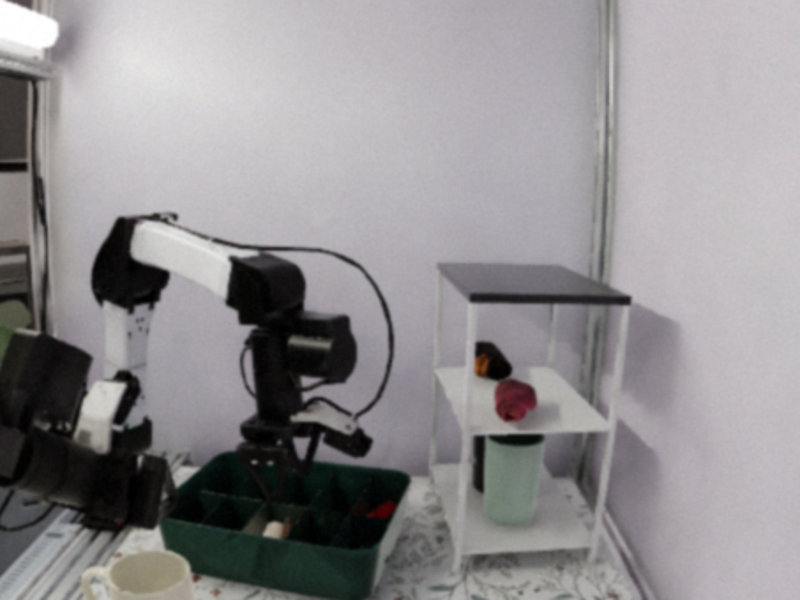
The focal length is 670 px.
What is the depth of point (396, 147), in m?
1.09
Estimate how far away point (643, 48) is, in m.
0.89
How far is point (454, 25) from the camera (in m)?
1.03
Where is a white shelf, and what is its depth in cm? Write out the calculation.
Location: (573, 415)
Edges: (524, 552), (534, 264)
Size in pixels = sqrt((534 - 524)^2 + (552 - 264)^2) = 288 px
Real size: about 40.5 cm
Depth = focal length * real size / size in pixels = 670 * 40.5 / 288 = 94.2 cm
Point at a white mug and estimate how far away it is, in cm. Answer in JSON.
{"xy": [161, 585], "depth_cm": 73.1}
